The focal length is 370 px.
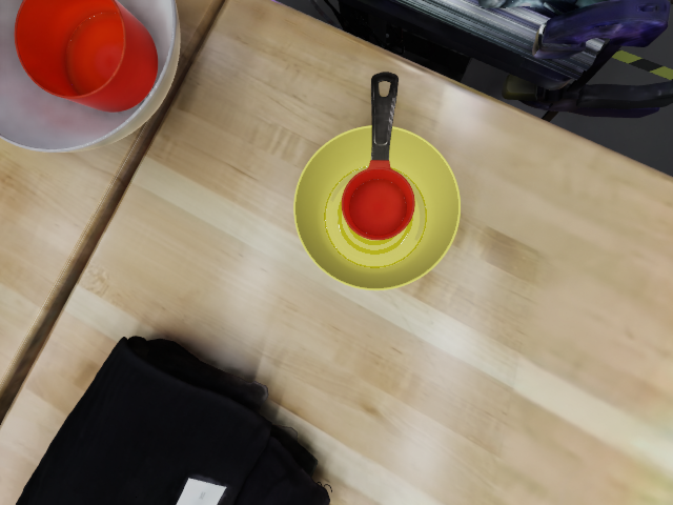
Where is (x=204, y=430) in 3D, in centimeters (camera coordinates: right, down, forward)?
(-9.7, 13.0, 27.2)

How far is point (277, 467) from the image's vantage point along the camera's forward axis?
0.285 m

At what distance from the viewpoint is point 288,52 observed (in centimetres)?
33.1

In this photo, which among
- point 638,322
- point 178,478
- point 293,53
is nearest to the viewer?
point 178,478

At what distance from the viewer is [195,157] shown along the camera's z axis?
33.5 centimetres

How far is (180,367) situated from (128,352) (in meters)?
0.042

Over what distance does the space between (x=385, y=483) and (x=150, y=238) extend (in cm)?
28.8

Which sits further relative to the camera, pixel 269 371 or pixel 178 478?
pixel 269 371

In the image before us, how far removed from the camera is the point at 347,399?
12.09 inches

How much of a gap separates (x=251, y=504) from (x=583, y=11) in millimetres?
457

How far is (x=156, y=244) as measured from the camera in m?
0.333

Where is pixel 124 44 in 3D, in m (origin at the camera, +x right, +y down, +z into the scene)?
(-0.156, -0.153, 0.274)

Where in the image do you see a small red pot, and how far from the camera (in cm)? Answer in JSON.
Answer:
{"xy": [369, 211], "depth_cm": 30.2}

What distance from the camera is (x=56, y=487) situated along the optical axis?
0.283 m

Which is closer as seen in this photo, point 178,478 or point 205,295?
point 178,478

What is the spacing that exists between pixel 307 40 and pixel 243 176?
0.133m

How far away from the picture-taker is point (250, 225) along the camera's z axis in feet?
1.067

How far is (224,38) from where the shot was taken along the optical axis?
13.33 inches
